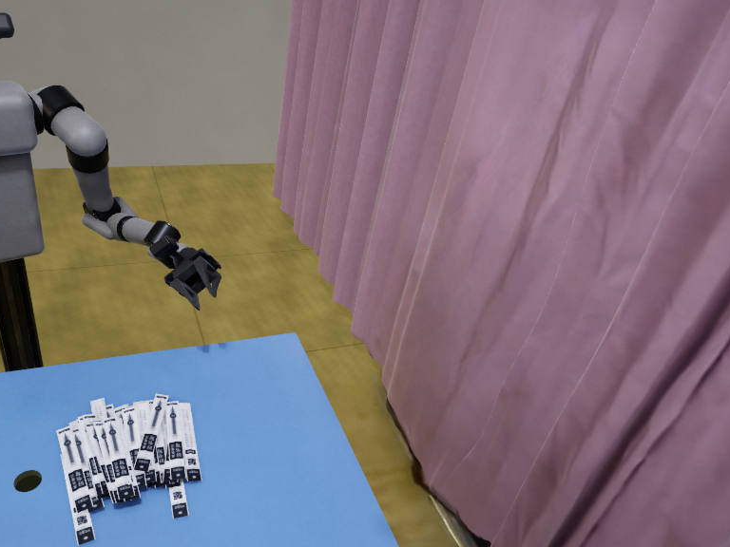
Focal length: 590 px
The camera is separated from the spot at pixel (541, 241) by 155 cm.
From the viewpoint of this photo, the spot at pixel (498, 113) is 164 cm away.
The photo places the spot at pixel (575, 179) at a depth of 144 cm.
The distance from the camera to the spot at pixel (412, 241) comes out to 217 cm.
